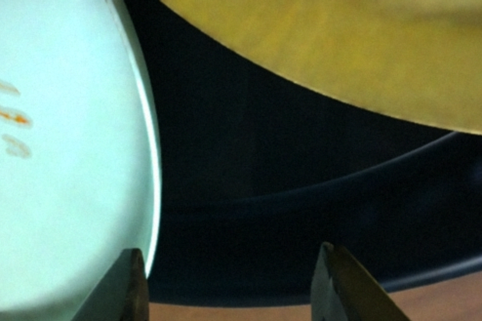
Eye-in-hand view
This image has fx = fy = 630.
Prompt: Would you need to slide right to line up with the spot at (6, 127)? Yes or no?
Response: No.

